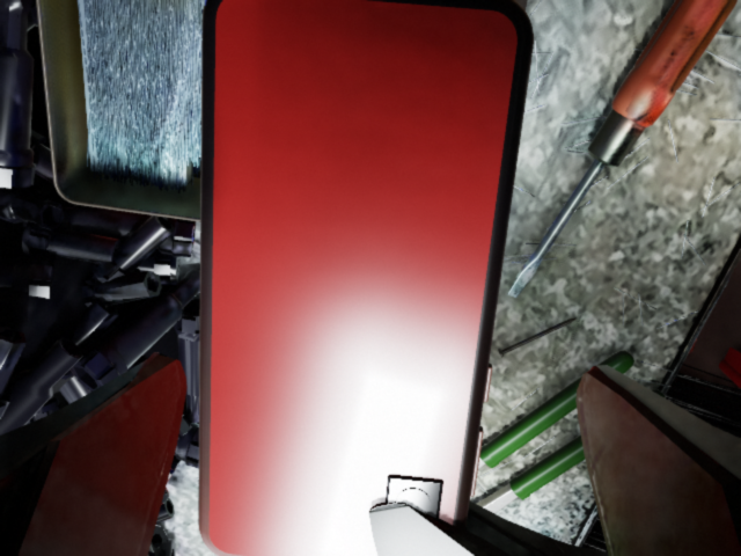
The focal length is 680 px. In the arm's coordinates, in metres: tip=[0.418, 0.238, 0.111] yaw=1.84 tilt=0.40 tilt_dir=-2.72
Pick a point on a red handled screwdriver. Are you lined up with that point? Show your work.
Red handled screwdriver: at (659, 73)
Where the gripper would land: (388, 269)
Offset right in the image ≈ 0.102 m
Offset up in the image ≈ 0.030 m
Image right, in the arm's axes = (cos(yaw), sin(yaw)) = (cos(1.84), sin(1.84)) = (-0.266, 0.964)
Image up, in the arm's axes = (-sin(yaw), cos(yaw)) = (-0.964, -0.266)
Move = offset right × image right + offset up × image up = 0.102 × (-0.266, 0.964) + 0.030 × (-0.964, -0.266) = (-0.056, 0.090) m
Target = tip + move = (0.418, 0.238) + (-0.056, 0.090) = (0.362, 0.328) m
Length of the move = √((-0.056)² + 0.090²) = 0.106 m
Lined up (within 0.02 m)? 0.106 ≥ 0.02, so no
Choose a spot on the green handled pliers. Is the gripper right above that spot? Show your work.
Green handled pliers: at (532, 423)
Where the gripper would land: (388, 269)
Offset right in the image ≈ 0.075 m
Offset up in the image ≈ -0.157 m
Image right, in the arm's axes = (cos(yaw), sin(yaw)) = (cos(1.84), sin(1.84)) = (-0.266, 0.964)
Image up, in the arm's axes = (-sin(yaw), cos(yaw)) = (-0.964, -0.266)
Move = offset right × image right + offset up × image up = 0.075 × (-0.266, 0.964) + (-0.157) × (-0.964, -0.266) = (0.131, 0.114) m
Target = tip + move = (0.418, 0.238) + (0.131, 0.114) = (0.549, 0.352) m
Length of the move = √(0.131² + 0.114²) = 0.174 m
Lined up (within 0.02 m)? 0.174 ≥ 0.02, so no
